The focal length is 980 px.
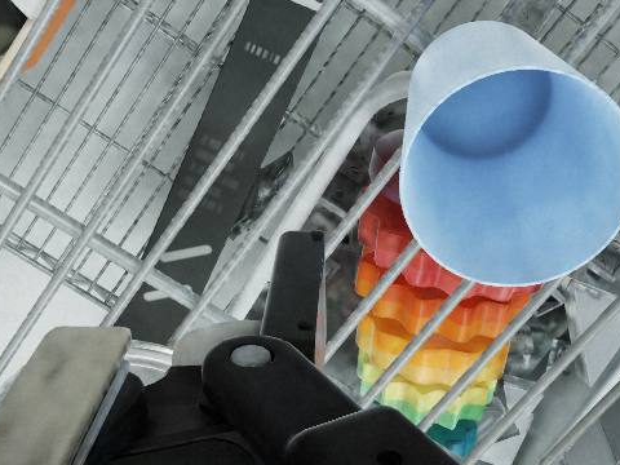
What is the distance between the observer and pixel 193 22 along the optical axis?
0.988 meters

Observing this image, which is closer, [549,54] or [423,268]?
[549,54]

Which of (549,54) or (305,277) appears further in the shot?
(549,54)

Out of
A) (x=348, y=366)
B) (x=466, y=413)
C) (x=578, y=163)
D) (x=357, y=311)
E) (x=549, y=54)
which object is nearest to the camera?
(x=549, y=54)

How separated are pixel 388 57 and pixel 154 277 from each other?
96 millimetres

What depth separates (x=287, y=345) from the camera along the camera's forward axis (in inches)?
4.66

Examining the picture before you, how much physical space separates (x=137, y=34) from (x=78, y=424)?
938 millimetres

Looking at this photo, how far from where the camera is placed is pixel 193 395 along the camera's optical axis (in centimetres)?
12.0

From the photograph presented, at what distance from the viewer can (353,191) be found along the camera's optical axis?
0.793 metres

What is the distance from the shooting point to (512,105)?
0.259 meters

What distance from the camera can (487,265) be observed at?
216mm

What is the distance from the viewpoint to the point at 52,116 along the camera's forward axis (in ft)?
3.400

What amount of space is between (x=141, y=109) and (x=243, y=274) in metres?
0.217

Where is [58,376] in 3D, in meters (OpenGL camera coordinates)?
(-0.027, -0.015, -0.105)

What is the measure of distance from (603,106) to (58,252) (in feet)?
3.154

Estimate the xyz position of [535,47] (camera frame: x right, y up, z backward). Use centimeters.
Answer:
(5.0, 4.1, -21.6)

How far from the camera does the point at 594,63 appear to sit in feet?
3.238
